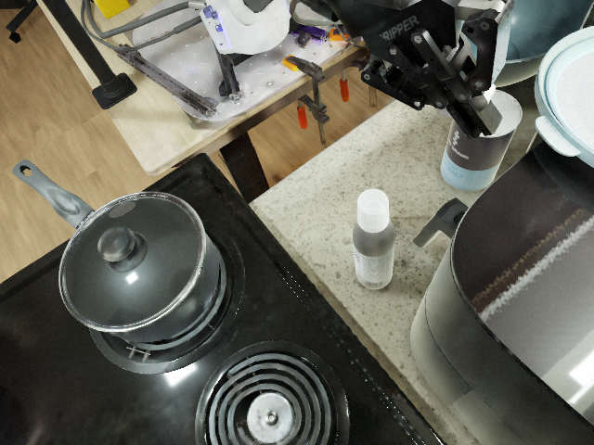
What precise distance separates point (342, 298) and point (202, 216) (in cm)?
24.9

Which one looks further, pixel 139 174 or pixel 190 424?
pixel 139 174

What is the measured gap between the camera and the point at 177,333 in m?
0.586

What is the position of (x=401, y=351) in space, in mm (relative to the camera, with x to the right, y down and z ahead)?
(142, 176, 608)

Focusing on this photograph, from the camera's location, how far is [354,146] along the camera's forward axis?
0.780 meters

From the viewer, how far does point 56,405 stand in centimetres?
59.1

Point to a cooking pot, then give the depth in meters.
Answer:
[79,215], 0.611 meters

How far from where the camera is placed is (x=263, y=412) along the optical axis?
53.9 centimetres

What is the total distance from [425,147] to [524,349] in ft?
1.633

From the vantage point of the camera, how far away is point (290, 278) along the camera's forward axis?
61.8 cm

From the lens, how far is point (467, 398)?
1.517 ft

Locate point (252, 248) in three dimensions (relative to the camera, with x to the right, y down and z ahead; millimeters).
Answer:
(-65, 39, 658)

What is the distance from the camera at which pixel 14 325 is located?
656mm

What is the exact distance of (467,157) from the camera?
2.092 feet

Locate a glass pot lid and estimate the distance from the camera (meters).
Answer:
[117, 262], 0.534 meters

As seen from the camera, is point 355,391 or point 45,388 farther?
point 45,388

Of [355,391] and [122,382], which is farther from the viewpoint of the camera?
[122,382]

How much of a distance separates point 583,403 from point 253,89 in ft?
2.676

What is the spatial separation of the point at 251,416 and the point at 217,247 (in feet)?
0.770
